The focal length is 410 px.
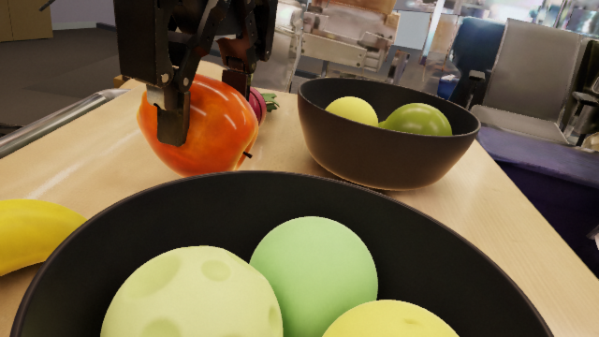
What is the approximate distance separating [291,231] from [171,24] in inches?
6.25

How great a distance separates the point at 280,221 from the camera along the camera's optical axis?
0.725ft

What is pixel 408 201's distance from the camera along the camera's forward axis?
0.35 metres

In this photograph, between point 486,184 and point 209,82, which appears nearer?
point 209,82

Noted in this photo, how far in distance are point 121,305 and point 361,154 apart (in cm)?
22.7

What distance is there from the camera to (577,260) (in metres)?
0.30

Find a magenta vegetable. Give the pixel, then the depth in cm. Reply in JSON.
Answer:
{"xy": [269, 96], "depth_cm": 48.9}

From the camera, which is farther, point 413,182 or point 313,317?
point 413,182

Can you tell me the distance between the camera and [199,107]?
26.6 centimetres

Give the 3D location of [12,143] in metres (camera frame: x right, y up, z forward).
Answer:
(-0.274, 0.024, 0.390)

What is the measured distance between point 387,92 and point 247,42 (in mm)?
217

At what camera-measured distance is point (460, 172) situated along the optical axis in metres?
0.43

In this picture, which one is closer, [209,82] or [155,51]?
[155,51]

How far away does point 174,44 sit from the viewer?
0.24m

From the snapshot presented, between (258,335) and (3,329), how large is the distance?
130 mm

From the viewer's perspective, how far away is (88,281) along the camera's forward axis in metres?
0.15

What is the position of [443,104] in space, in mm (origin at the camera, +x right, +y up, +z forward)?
(150, 67, 428)

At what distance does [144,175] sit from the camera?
32.5 centimetres
